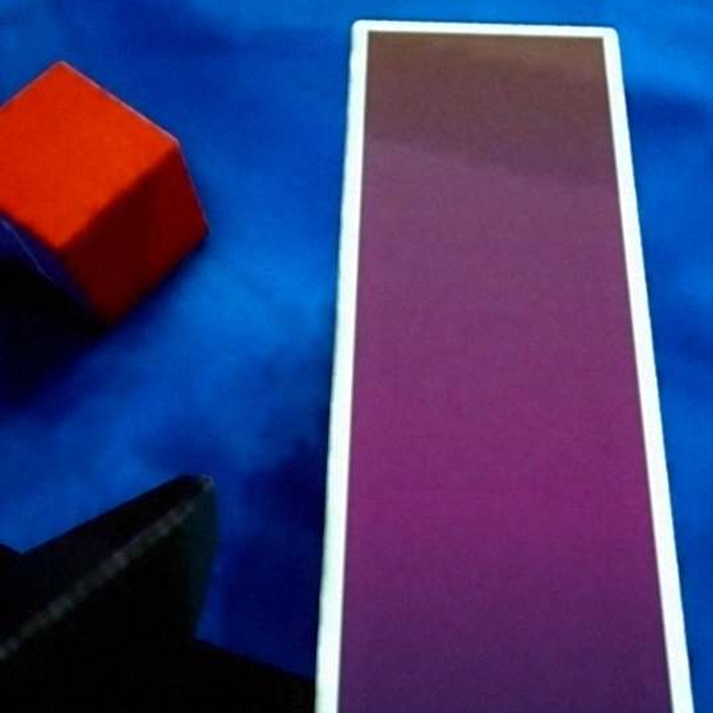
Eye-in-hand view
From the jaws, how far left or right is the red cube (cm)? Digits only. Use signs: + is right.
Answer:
-7.0
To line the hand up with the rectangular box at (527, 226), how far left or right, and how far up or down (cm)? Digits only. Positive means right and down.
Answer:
(0.7, -3.7)
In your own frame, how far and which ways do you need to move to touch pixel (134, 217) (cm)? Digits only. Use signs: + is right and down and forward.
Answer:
(-5.9, -3.0, 5.7)
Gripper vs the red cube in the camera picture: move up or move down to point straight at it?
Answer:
up
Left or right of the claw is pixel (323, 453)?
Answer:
left
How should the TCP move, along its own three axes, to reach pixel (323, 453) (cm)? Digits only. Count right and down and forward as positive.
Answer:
(-2.5, 1.3, 4.7)
